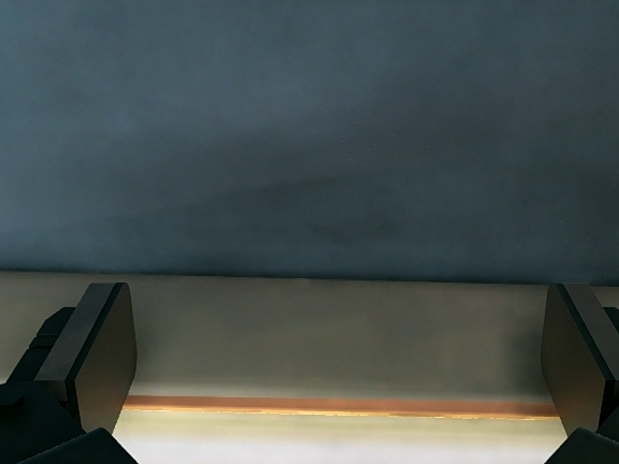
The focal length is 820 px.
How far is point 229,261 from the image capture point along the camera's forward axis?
19.5 cm

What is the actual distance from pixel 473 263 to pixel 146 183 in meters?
0.078

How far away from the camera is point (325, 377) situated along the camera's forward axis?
17.2 centimetres

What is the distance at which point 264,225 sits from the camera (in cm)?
18.8

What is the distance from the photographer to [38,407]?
0.124m

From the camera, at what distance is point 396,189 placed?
18.0 cm

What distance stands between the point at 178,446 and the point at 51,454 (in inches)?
2.74

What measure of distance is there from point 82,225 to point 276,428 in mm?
66

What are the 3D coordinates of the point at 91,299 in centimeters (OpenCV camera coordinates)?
(-4.1, 1.3, 15.7)

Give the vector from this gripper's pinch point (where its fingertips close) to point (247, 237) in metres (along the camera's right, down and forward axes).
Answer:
(-0.021, -0.015, 0.016)

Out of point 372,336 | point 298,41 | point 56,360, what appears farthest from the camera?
point 372,336

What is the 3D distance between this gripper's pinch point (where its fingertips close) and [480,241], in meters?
0.038

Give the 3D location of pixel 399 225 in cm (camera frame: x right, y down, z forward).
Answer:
(2.0, -0.2, 18.6)

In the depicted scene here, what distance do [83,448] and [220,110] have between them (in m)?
0.082

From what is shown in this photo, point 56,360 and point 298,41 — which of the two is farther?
point 298,41

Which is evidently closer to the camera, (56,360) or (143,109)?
(56,360)

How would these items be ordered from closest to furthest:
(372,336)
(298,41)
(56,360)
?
1. (56,360)
2. (298,41)
3. (372,336)

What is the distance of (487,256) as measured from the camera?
0.190 m

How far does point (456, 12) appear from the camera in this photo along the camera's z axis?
15.3 cm

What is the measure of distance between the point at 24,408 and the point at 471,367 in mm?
92

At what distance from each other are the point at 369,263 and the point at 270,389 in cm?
4.1

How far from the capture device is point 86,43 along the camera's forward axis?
6.36 inches

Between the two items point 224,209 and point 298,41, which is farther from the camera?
point 224,209

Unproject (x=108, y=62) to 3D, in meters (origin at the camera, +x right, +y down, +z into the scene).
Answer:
(-0.040, -0.034, 0.164)

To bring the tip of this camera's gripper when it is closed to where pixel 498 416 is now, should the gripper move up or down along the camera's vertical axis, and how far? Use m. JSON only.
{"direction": "down", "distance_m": 0.021}

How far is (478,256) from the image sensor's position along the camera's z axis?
19.1cm

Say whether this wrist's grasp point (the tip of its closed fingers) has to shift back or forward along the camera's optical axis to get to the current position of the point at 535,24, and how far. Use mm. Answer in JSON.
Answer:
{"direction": "back", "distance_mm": 21}
